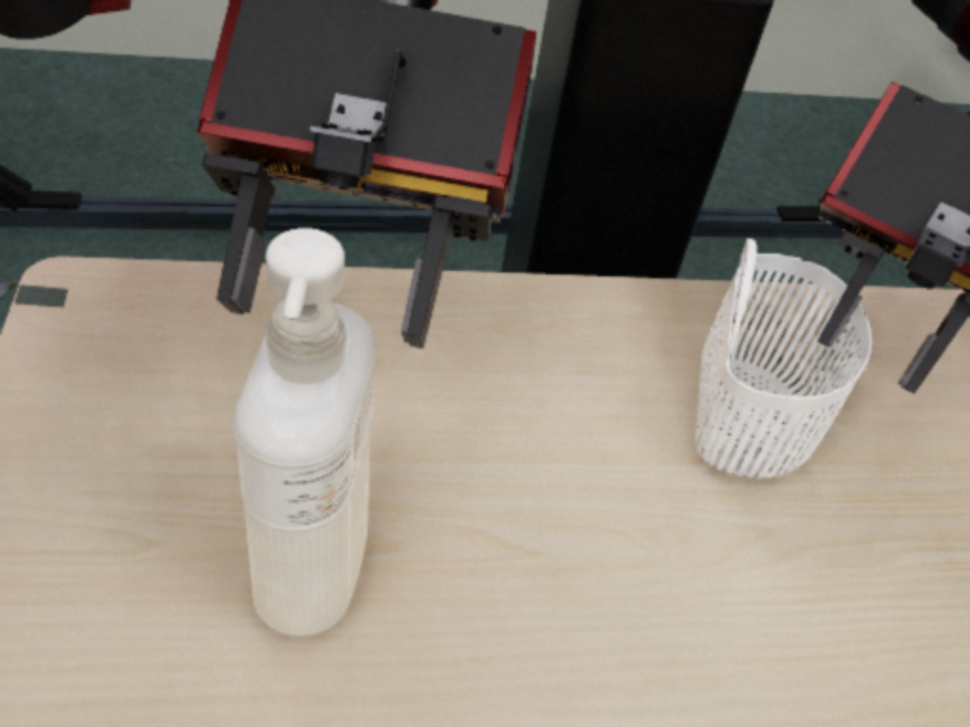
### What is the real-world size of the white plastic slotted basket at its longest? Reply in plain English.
End to end, the white plastic slotted basket spans about 160 mm.

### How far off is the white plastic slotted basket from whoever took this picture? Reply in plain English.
The camera is separated from the white plastic slotted basket by 638 mm.

